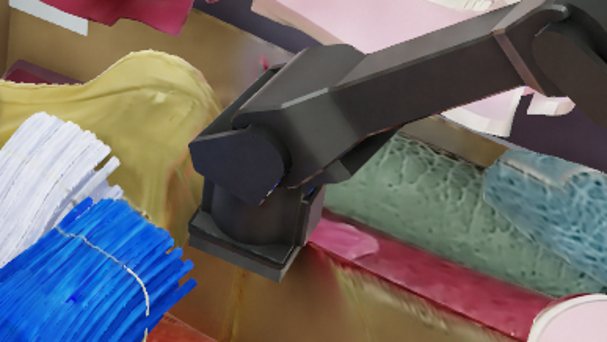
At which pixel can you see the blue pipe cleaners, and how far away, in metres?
(39, 312), 2.203 metres

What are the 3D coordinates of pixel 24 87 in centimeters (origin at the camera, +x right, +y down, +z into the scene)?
(-17.8, -5.4, 242.1)

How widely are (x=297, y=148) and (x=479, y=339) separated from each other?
463mm

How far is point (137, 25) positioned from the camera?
280.0 centimetres

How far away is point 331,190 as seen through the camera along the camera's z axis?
2.678m

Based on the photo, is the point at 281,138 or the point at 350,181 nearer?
the point at 281,138

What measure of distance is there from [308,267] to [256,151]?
46.3 centimetres

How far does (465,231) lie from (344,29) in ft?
0.700

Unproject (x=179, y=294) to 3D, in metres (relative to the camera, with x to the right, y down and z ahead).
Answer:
(-0.074, 0.074, 2.277)

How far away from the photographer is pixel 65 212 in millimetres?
2275

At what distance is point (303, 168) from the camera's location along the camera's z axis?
2189mm

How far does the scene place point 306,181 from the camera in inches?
86.49

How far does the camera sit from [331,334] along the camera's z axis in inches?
106.66

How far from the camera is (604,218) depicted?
2.606m

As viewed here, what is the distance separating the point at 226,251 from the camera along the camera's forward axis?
7.509 feet

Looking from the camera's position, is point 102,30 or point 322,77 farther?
point 102,30

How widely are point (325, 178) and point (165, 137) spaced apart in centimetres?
19.4

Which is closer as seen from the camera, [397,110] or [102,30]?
[397,110]
